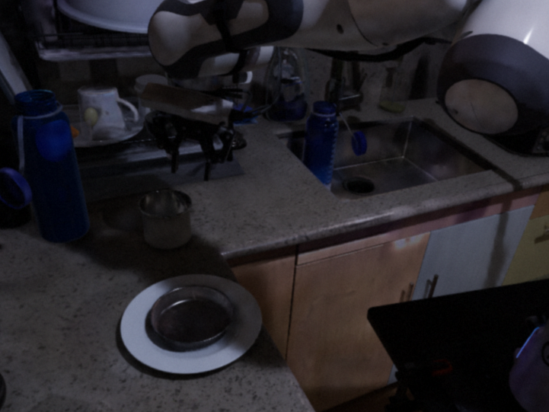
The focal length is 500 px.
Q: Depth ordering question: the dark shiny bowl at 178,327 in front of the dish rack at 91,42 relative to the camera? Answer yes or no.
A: yes
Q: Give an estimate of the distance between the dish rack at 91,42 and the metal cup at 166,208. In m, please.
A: 0.426
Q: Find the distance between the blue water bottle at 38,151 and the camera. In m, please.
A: 0.890
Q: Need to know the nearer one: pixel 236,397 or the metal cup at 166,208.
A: pixel 236,397
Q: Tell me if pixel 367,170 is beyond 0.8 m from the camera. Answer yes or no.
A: yes
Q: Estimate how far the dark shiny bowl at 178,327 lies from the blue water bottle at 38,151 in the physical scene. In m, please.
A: 0.379
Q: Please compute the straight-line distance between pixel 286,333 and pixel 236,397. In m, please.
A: 0.558
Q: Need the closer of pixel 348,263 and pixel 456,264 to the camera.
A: pixel 348,263
